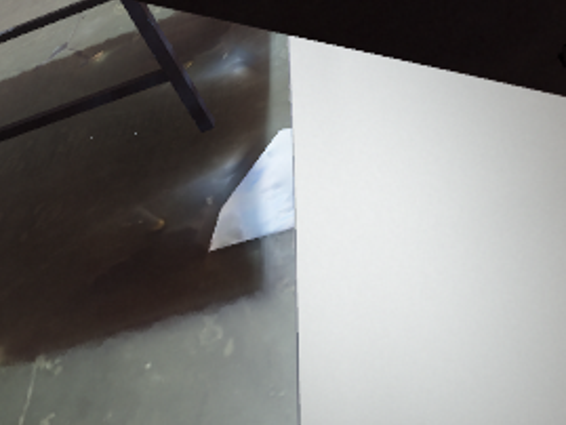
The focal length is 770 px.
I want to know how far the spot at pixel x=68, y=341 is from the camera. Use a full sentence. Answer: The spot at pixel x=68, y=341 is at a depth of 5.7 feet.
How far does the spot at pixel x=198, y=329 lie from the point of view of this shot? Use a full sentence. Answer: In camera coordinates, the spot at pixel x=198, y=329 has a depth of 5.2 feet.
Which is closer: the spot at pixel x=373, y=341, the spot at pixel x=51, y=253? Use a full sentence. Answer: When the spot at pixel x=373, y=341 and the spot at pixel x=51, y=253 are compared by distance to the camera, the closer is the spot at pixel x=373, y=341.
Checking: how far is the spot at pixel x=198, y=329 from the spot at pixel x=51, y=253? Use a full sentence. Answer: distance from the spot at pixel x=198, y=329 to the spot at pixel x=51, y=253 is roughly 1.9 feet
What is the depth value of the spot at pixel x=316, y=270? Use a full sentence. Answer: The estimated depth of the spot at pixel x=316, y=270 from the camera is 1.2 feet.
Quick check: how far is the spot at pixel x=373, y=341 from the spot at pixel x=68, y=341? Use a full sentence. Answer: The estimated distance from the spot at pixel x=68, y=341 to the spot at pixel x=373, y=341 is 4.9 feet.
